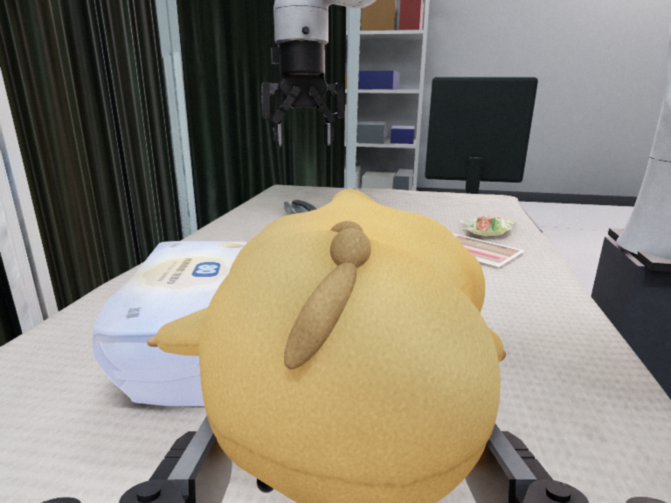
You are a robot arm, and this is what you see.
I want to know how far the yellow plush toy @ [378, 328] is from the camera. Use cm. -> 10.7 cm
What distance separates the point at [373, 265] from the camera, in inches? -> 4.8 in
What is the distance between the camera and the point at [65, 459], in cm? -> 30.3 cm
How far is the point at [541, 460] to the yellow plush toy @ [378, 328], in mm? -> 269 mm
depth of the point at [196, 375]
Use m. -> 0.334 m
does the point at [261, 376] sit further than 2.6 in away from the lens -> yes
